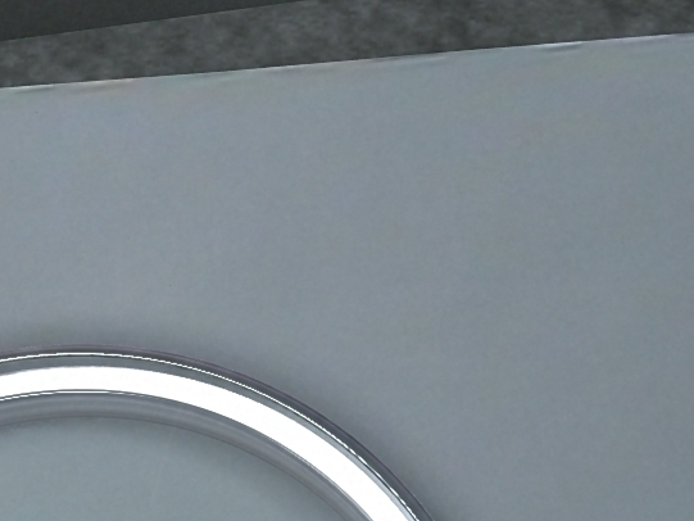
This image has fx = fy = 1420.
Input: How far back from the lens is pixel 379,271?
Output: Roughly 0.380 m.
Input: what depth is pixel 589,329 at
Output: Roughly 0.371 m.
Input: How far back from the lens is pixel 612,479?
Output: Roughly 0.347 m.
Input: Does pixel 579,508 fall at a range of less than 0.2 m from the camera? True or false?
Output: False.
